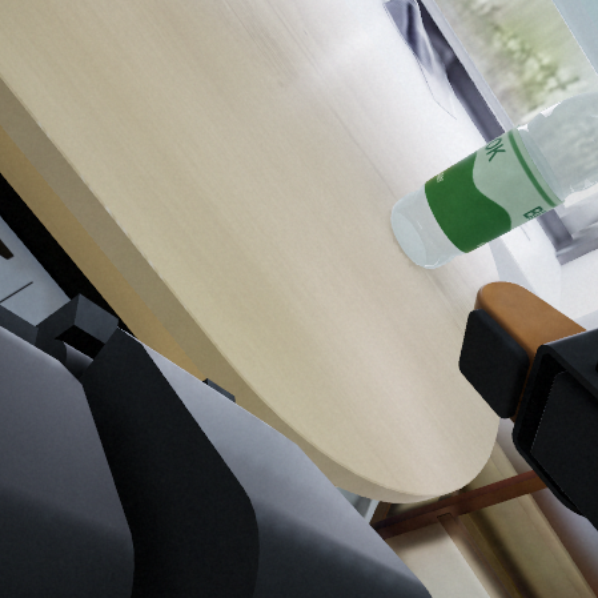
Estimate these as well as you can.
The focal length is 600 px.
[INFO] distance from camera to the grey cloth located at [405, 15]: 41.9 inches
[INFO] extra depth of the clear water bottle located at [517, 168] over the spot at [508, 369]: 9.6 inches
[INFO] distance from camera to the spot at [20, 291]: 12.2 inches
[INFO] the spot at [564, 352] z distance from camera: 5.2 inches
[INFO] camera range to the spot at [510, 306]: 6.0 inches
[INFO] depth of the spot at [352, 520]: 2.0 inches
